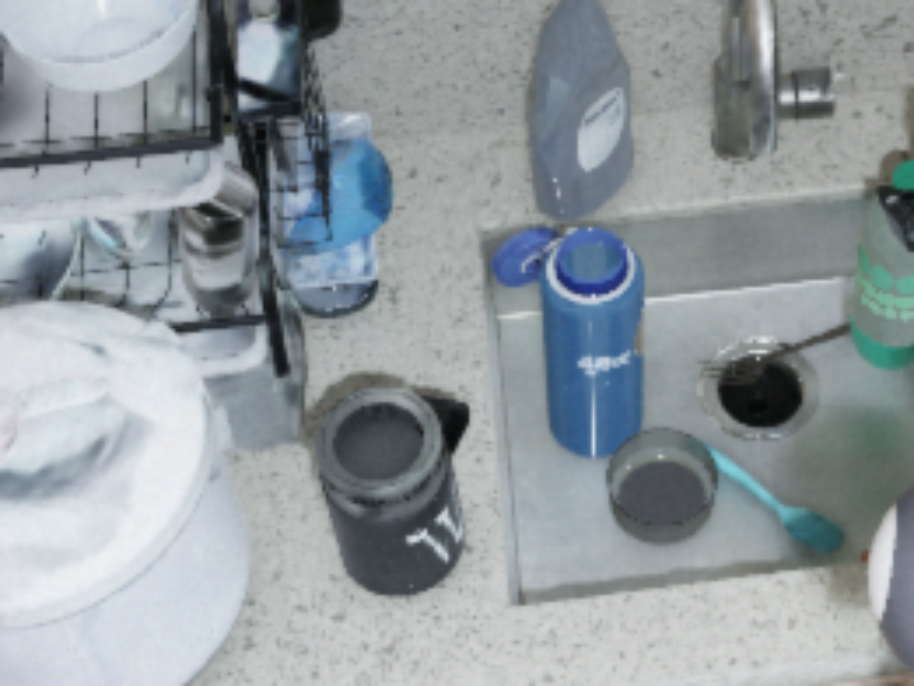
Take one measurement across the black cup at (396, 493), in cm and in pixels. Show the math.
Real size: about 11.0 cm
Opposite edges: (322, 491), (457, 495)
Size in the image = sqrt((457 - 322)^2 + (495 - 491)^2) = 135 px
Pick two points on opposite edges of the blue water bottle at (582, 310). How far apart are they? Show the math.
Real size: about 21.3 cm
Opposite edges: (552, 227), (628, 436)
Size in the image = sqrt((628 - 552)^2 + (436 - 227)^2) = 222 px
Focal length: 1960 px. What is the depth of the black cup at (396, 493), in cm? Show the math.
Distance = focal length * real size / size in the image = 1960 * 11.0 / 135 = 159.7 cm
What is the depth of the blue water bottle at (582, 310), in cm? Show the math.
Distance = focal length * real size / size in the image = 1960 * 21.3 / 222 = 188.1 cm
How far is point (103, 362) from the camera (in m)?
1.48
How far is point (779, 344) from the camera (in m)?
1.99
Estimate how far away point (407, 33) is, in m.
1.83
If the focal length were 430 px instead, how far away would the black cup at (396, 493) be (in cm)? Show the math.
Distance = focal length * real size / size in the image = 430 * 11.0 / 135 = 35.0 cm
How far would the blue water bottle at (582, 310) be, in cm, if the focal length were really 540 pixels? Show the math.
Distance = focal length * real size / size in the image = 540 * 21.3 / 222 = 51.8 cm
